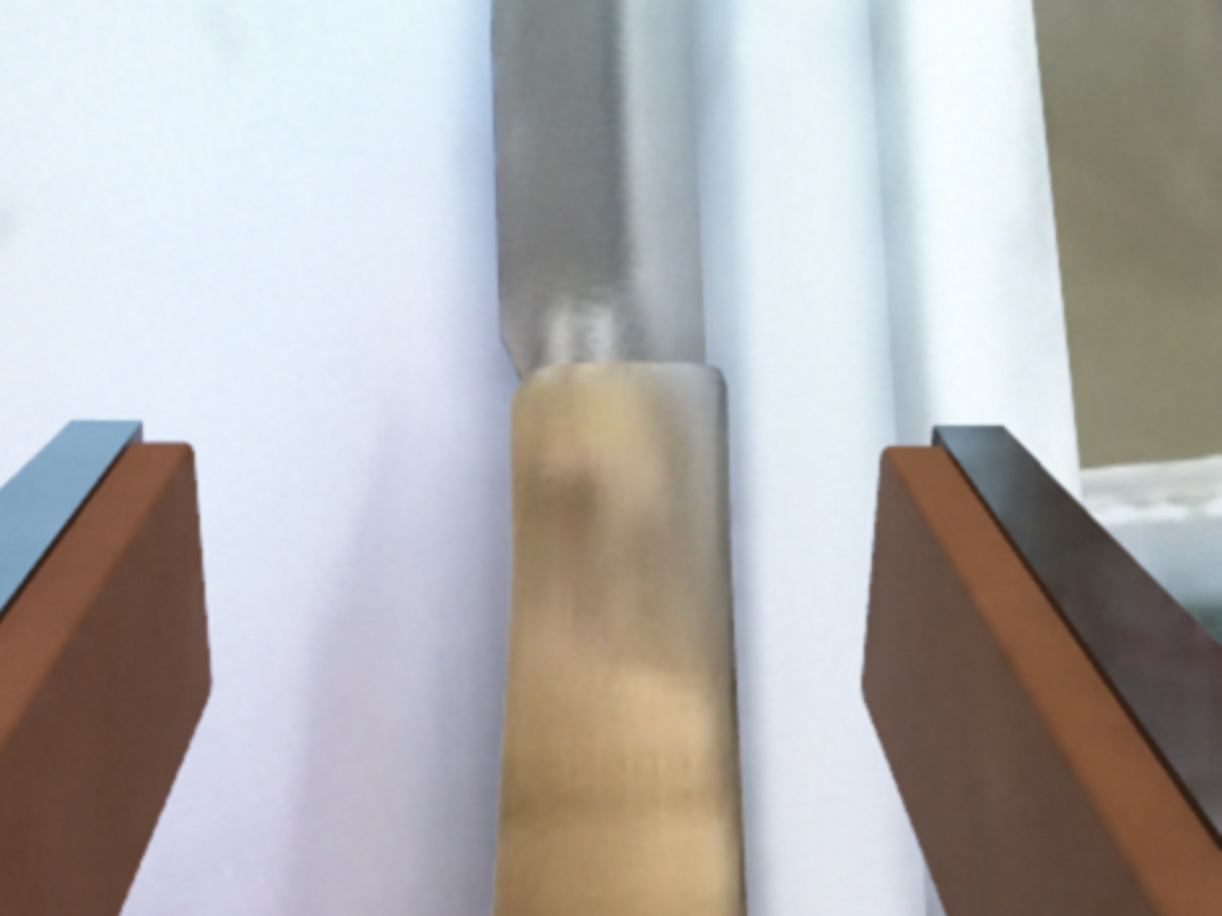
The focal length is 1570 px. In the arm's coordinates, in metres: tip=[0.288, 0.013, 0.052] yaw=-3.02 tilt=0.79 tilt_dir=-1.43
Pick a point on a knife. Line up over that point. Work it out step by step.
Knife: at (603, 188)
Going straight down, the gripper lands at: (547, 827)
Gap right in the picture ~ 0.006 m
Gap up in the picture ~ 0.072 m
Picture right, in the arm's axes = (cos(yaw), sin(yaw)) = (cos(-3.02), sin(-3.02)) = (-0.993, -0.121)
Picture up, in the arm's axes = (-sin(yaw), cos(yaw)) = (0.121, -0.993)
Move = gap right * picture right + gap up * picture up = 0.006 * (-0.993, -0.121) + 0.072 * (0.121, -0.993) = (0.003, -0.072) m
Target = tip + move = (0.288, 0.013) + (0.003, -0.072) = (0.291, -0.059) m
Distance to move = sqrt(0.003**2 + (-0.072)**2) = 0.072 m
Already lined up (within 0.02 m)? 0.072 >= 0.02, so no
